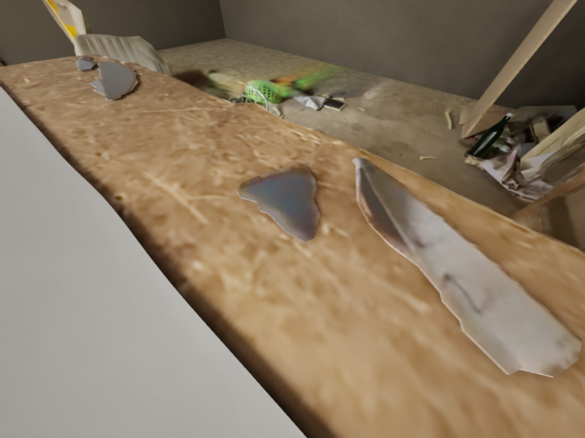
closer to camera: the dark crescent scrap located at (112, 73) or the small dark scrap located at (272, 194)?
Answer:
small dark scrap
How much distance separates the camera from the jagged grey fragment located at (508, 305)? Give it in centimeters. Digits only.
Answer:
6.8
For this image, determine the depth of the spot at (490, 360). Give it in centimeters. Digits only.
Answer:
6.0
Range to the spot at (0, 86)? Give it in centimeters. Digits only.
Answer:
16.4
